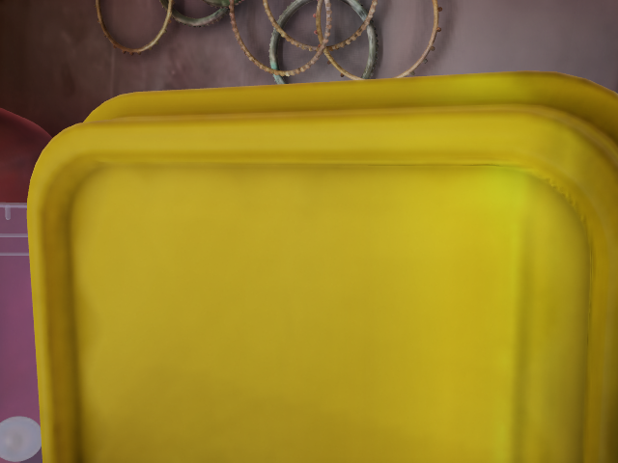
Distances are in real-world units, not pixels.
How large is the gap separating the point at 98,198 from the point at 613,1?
0.755 feet

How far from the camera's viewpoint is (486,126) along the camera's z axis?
0.209ft

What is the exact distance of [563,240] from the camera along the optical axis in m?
0.07

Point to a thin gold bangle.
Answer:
(437, 29)

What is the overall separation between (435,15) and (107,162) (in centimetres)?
20.9

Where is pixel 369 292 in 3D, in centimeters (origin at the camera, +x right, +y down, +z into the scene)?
(0.7, 0.7, 7.6)

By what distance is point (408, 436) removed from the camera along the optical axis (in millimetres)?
76

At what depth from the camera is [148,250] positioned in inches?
3.50

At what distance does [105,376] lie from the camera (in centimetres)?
9.5

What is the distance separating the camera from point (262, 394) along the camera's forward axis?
8.4cm

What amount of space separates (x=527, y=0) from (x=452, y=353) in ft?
0.75

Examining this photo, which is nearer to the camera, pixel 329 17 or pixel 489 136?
pixel 489 136

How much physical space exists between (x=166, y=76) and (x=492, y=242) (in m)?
0.30

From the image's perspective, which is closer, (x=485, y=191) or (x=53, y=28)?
(x=485, y=191)

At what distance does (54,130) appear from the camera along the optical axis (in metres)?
0.38

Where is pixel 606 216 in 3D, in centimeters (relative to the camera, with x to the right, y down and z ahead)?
(2.8, -0.1, 6.0)

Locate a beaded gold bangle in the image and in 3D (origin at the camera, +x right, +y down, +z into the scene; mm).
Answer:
(298,71), at (-5, -74, 296)

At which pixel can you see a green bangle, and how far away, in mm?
(189,20), 322 mm

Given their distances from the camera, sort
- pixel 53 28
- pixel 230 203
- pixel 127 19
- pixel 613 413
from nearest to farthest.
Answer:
1. pixel 613 413
2. pixel 230 203
3. pixel 127 19
4. pixel 53 28

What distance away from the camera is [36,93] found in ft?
1.25
